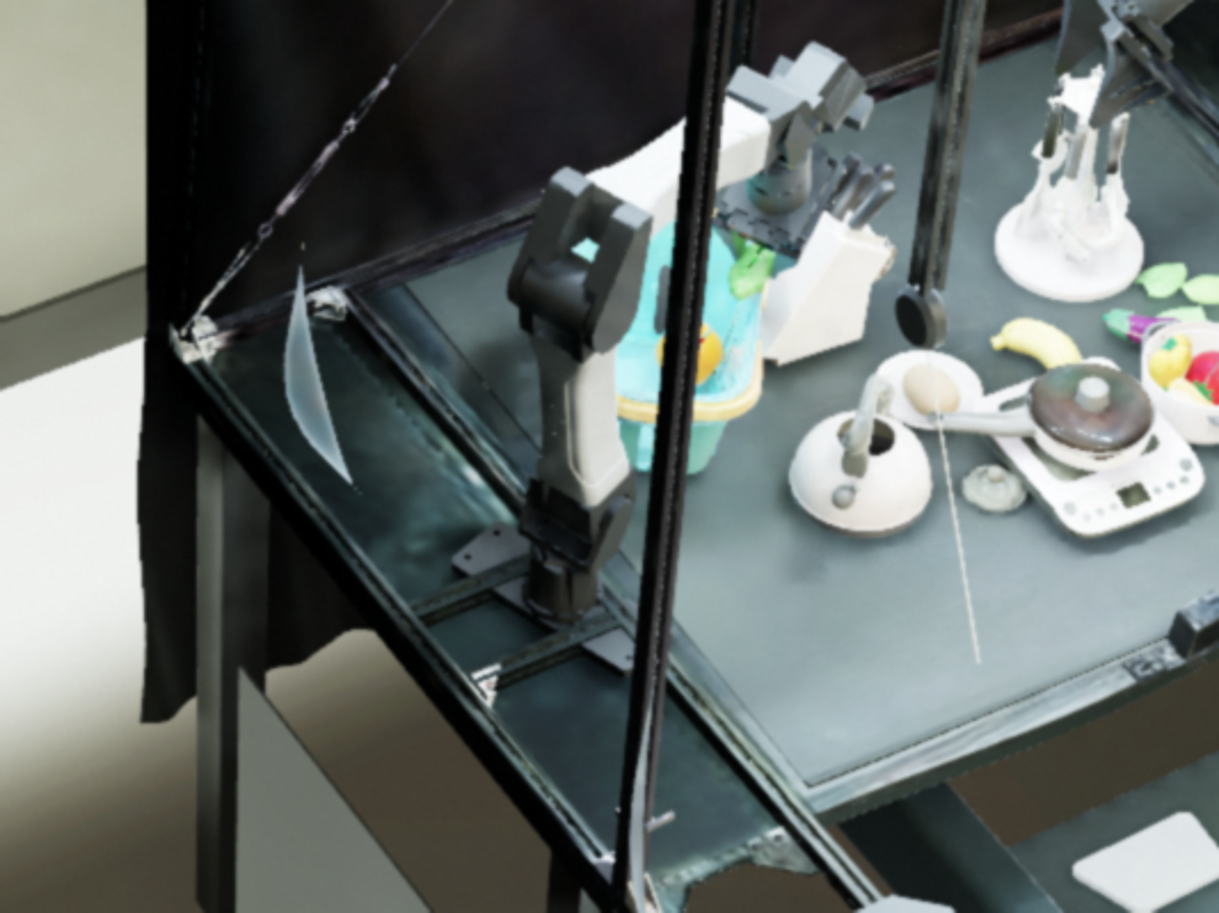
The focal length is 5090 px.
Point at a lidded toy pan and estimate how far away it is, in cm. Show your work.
Pixel: (1094, 424)
Edges: (1027, 408), (1154, 408)
Apparent span = 1154 - 1027 = 127 px
Physical span ~ 11.5 cm
Distance = focal length * physical span / apparent span = 5090 * 11.5 / 127 = 460.9 cm
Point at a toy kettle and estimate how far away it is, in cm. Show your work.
Pixel: (861, 465)
Edges: (821, 421), (913, 523)
Apparent span = sqrt((913 - 821)**2 + (523 - 421)**2) = 137 px
Physical span ~ 12.2 cm
Distance = focal length * physical span / apparent span = 5090 * 12.2 / 137 = 453.3 cm
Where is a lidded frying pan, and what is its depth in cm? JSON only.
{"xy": [1014, 429], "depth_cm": 453.1}
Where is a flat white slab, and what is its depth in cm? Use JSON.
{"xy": [1190, 866], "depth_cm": 454.4}
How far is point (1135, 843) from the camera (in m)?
4.560
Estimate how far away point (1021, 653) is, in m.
4.419
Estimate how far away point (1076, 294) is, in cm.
474.4
